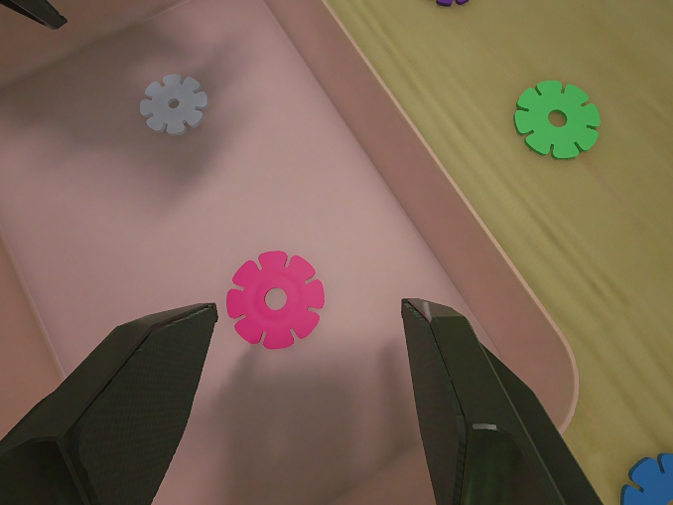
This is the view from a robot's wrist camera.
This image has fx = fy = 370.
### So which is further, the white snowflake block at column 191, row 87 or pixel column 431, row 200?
It would be the white snowflake block at column 191, row 87.

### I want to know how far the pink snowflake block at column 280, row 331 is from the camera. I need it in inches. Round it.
Around 6 in.

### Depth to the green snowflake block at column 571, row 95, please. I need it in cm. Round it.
Roughly 18 cm from the viewpoint.

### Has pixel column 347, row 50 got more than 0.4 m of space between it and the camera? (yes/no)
no

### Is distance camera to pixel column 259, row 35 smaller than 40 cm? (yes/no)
yes

